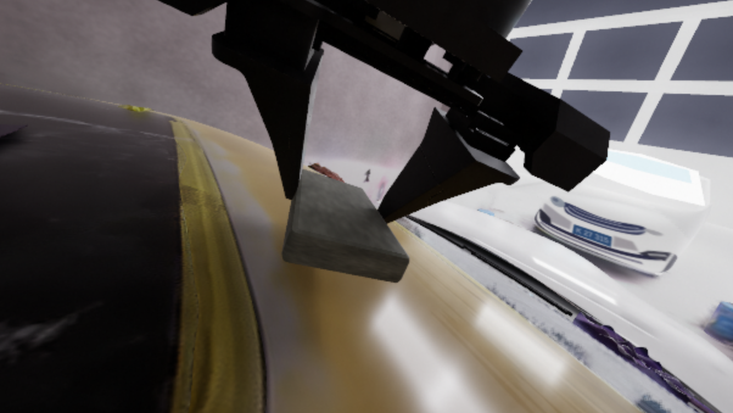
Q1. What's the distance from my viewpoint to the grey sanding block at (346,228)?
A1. 108 millimetres

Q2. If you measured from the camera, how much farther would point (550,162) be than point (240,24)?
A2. 27 millimetres

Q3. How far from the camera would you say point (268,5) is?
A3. 69 millimetres

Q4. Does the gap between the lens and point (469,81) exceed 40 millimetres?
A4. yes

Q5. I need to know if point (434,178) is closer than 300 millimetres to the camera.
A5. yes

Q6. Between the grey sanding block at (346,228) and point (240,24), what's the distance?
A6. 77 millimetres

